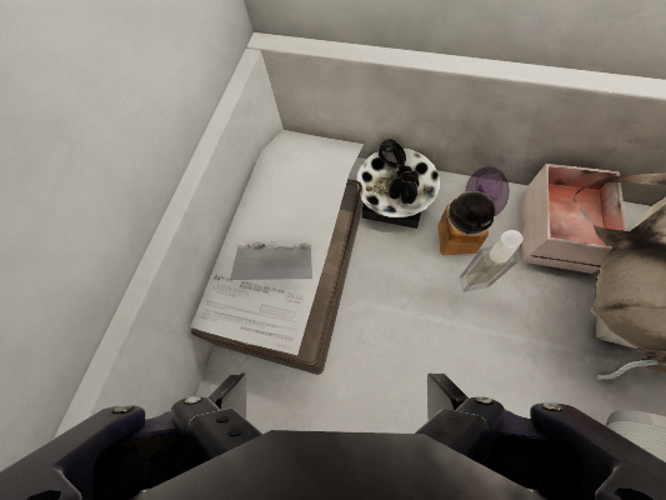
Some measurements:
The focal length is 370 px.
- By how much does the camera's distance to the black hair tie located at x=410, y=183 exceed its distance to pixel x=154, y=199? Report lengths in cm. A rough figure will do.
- 13 centimetres
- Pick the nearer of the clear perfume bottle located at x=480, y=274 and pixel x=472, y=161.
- the clear perfume bottle located at x=480, y=274
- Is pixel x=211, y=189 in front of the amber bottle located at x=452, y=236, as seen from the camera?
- yep
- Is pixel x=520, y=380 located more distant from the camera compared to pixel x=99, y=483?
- yep
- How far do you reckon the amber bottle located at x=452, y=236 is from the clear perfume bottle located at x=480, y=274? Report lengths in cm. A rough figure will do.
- 5 centimetres
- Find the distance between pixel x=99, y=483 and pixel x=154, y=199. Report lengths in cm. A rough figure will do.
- 23 centimetres
